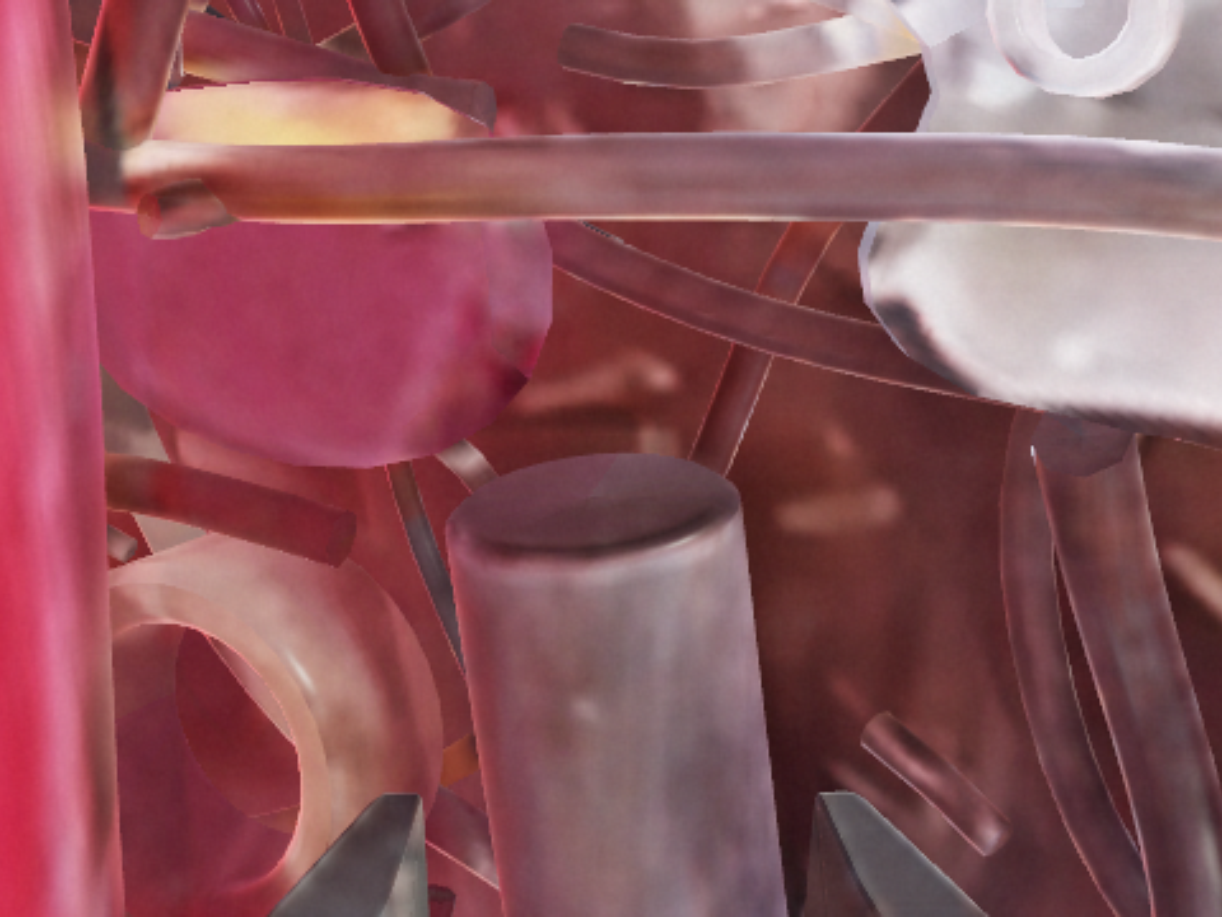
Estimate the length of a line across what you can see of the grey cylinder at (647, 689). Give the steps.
True size ≈ 2.2 cm
Edge pixels: (471, 709), (760, 677)
Size in pixels = √((760 − 471)² + (709 − 677)²) = 291 px
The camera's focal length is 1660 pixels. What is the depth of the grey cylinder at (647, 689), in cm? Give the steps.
Distance = focal length × true size / size in pixels = 1660 × 2.2 / 291 = 12.5 cm
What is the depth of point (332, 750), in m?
0.128
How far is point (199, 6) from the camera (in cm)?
14.1
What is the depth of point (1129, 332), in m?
0.096
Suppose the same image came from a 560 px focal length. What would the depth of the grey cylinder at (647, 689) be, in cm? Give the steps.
Distance = focal length × true size / size in pixels = 560 × 2.2 / 291 = 4.2 cm
